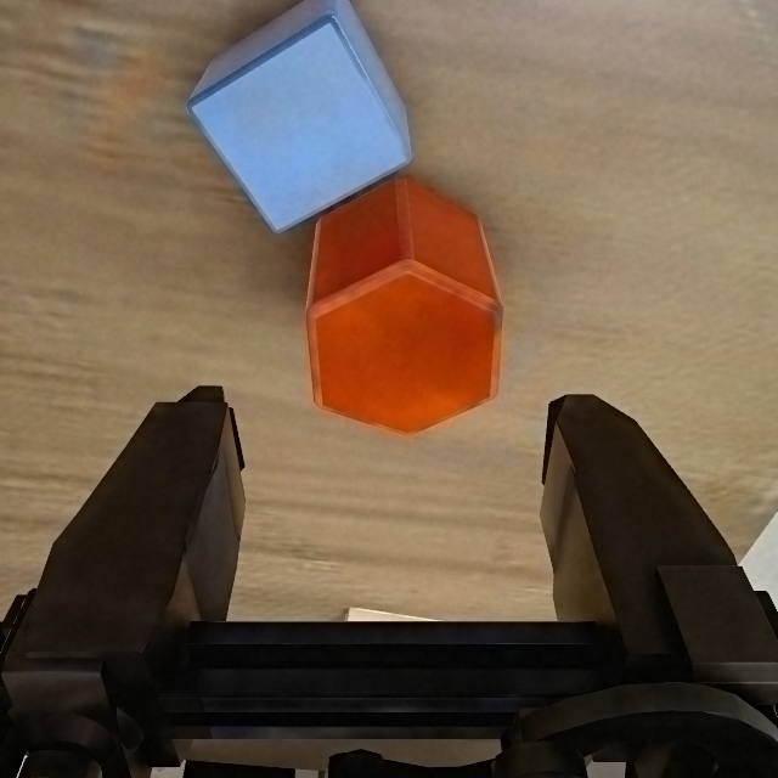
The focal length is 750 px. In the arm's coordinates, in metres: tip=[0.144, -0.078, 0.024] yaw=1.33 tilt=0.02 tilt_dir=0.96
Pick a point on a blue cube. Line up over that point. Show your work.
Blue cube: pixel (319, 71)
Where the gripper would land: (390, 360)
Offset right in the picture ≈ -0.011 m
Offset up in the picture ≈ 0.051 m
Picture right, in the arm's axes = (cos(yaw), sin(yaw)) = (cos(1.33), sin(1.33)) = (0.238, 0.971)
Picture up, in the arm's axes = (-sin(yaw), cos(yaw)) = (-0.971, 0.238)
Move = offset right · picture right + offset up · picture up = -0.011 · (0.238, 0.971) + 0.051 · (-0.971, 0.238) = (-0.052, 0.001) m
Target = tip + move = (0.144, -0.078) + (-0.052, 0.001) = (0.092, -0.077) m
Length of the move = √((-0.052)² + 0.001²) = 0.052 m
Already lined up (within 0.02 m)? 0.052 ≥ 0.02, so no
